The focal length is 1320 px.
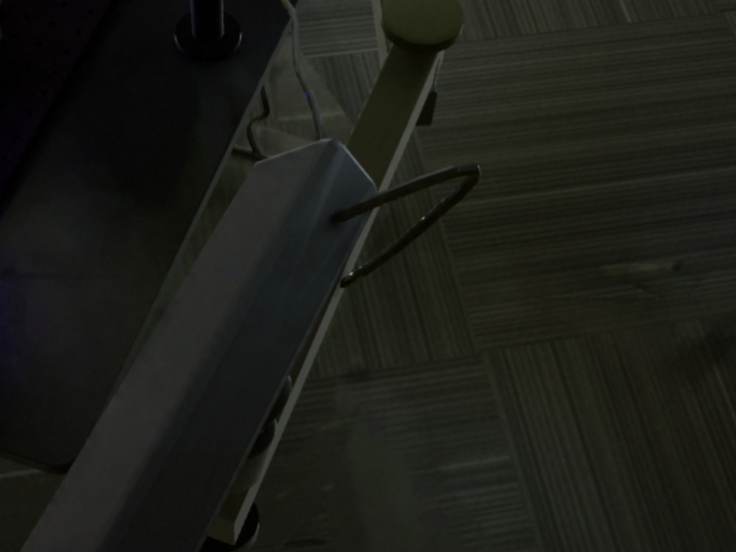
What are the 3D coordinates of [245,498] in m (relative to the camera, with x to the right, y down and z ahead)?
(-0.044, 0.080, 0.477)

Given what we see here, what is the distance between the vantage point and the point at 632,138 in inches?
87.65

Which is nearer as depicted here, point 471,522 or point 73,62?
point 73,62

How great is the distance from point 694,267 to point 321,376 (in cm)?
62.7

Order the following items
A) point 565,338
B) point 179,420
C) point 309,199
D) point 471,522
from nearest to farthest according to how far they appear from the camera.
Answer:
point 179,420
point 309,199
point 471,522
point 565,338

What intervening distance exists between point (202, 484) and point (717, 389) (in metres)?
1.716

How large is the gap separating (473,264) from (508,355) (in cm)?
16.6

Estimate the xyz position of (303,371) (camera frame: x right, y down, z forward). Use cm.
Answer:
(-2.5, 3.7, 51.3)

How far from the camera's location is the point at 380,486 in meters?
1.860

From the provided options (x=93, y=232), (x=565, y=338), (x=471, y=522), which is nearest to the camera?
(x=93, y=232)

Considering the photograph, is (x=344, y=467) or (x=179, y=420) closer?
(x=179, y=420)

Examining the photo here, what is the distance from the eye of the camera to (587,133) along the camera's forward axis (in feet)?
7.300

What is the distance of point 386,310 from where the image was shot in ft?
6.605

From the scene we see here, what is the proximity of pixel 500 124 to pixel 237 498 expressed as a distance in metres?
1.800

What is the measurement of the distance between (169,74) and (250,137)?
85.9 centimetres

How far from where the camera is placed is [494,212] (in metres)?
2.124

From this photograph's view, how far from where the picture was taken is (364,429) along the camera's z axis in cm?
190.4

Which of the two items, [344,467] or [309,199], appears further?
[344,467]

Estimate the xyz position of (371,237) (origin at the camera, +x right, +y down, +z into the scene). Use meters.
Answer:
(0.006, -0.060, 2.082)

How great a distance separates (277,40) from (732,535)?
1.057 m

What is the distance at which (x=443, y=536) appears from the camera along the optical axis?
1827 millimetres

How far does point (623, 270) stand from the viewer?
2.083 meters

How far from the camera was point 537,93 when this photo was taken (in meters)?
2.264
